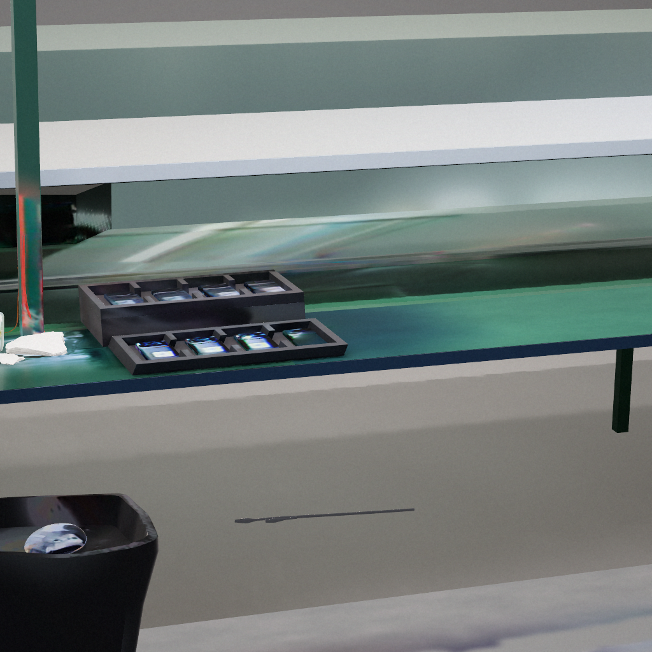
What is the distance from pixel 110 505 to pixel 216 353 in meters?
0.412

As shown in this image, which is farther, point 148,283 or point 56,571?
point 148,283

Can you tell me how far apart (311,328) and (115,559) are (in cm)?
85.3

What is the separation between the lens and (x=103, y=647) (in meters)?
3.814

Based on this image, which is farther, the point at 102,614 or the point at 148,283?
the point at 148,283

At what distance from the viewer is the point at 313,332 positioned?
4.312 m

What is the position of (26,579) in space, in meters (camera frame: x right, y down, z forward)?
(-0.592, 0.501, 3.703)

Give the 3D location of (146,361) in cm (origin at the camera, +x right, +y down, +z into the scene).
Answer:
(-38.6, 7.7, 403.6)

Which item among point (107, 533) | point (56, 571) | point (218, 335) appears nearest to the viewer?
point (56, 571)

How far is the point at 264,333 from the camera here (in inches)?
168.99

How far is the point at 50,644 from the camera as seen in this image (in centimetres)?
378.3

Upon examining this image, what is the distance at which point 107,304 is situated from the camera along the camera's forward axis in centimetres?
432.7

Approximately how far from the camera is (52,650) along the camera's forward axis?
3.788 m

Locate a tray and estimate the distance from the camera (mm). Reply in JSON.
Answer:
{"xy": [125, 346], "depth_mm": 4146}

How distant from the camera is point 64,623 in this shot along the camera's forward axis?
3769mm

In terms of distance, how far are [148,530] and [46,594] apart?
244 mm

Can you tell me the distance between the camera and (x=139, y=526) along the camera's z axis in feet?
12.702

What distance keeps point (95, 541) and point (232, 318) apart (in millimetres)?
654
